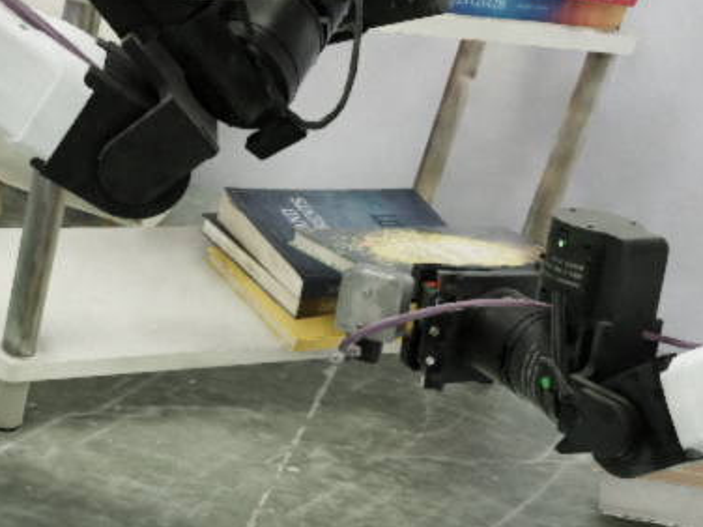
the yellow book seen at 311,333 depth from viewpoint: 107.8 cm
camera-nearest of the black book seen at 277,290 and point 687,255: The black book seen at 277,290
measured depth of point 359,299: 85.1 cm
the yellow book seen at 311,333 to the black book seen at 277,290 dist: 5.4 cm
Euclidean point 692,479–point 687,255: 38.2 cm
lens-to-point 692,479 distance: 105.8 cm
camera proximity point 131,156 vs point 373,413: Point 131,156
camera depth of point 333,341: 108.7 cm
